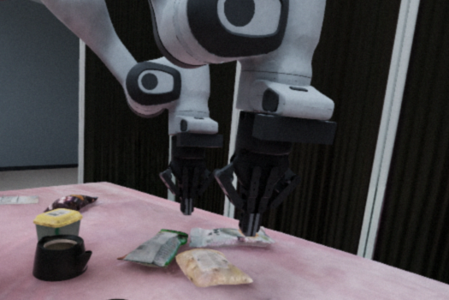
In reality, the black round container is 9.3 cm wide.
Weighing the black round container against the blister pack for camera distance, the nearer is the black round container.
